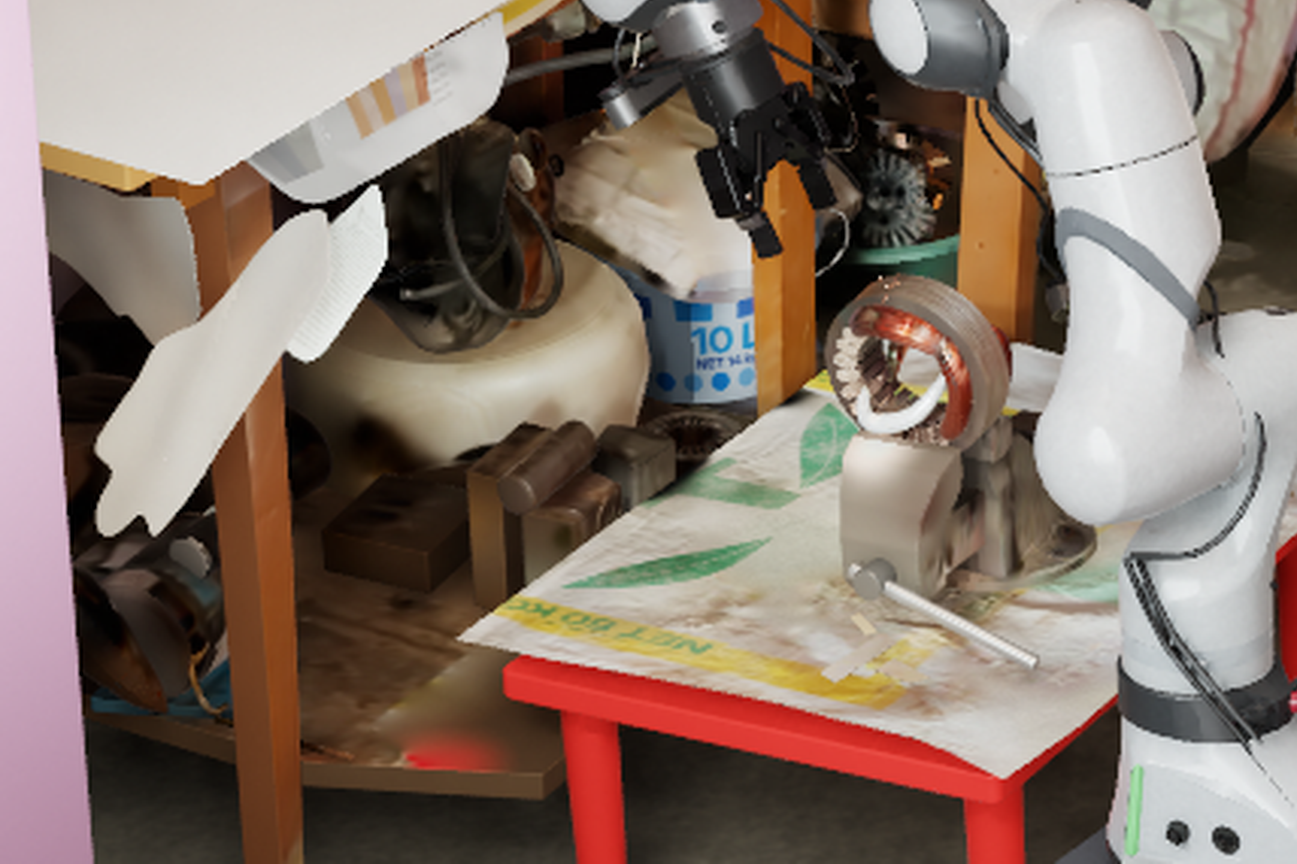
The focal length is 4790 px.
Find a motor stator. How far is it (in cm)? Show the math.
Location: (868, 389)
Endpoints: (827, 340), (1012, 377)
Span in pixels = √((1012 − 827)² + (377 − 340)²) = 189 px
Physical span ≈ 15.4 cm
Distance = focal length × physical span ÷ span in pixels = 4790 × 15.4 ÷ 189 = 390.3 cm
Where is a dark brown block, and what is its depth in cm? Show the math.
Location: (534, 525)
Endpoints: (345, 575), (606, 479)
Span in pixels = √((606 − 345)² + (575 − 479)²) = 278 px
Physical span ≈ 25.4 cm
Distance = focal length × physical span ÷ span in pixels = 4790 × 25.4 ÷ 278 = 437.6 cm
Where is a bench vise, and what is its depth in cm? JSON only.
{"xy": [983, 519], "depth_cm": 393.6}
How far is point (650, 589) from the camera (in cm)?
398.5
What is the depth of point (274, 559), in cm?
382.2
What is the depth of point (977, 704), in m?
3.762
